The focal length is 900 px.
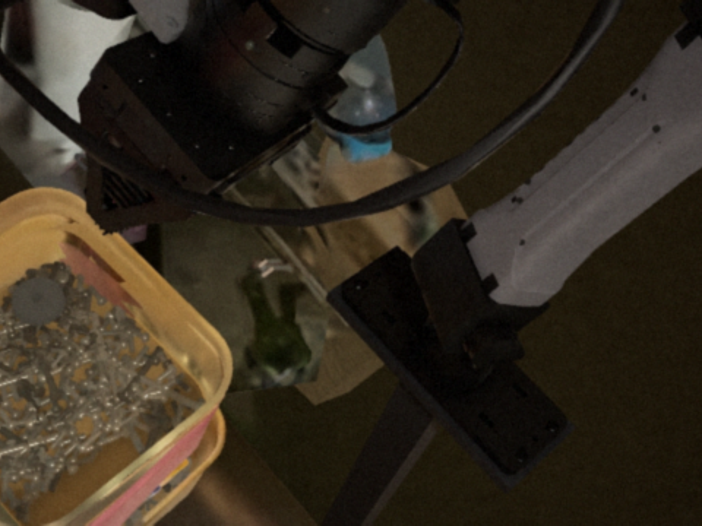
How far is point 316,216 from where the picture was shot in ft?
0.882

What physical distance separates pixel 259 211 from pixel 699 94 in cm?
28.8

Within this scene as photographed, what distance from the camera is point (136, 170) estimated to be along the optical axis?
286 millimetres

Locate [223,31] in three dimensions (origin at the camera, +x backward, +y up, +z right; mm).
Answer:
(-334, 86, -47)

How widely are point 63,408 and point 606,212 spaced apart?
33.9 centimetres

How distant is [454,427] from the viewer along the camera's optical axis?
68.9 centimetres

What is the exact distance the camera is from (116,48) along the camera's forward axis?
343 millimetres

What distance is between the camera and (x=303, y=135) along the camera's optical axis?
41.5cm

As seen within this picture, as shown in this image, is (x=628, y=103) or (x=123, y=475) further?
(x=628, y=103)

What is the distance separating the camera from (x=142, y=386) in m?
0.544

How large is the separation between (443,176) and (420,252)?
1.185 feet

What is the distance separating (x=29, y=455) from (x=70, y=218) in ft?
0.473

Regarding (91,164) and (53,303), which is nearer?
(91,164)

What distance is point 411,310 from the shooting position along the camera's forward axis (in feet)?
2.382

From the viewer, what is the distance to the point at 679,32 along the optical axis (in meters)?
0.473

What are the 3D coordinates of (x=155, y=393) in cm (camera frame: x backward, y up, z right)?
(-54.4, -7.9, -11.7)

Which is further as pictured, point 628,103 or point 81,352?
point 81,352
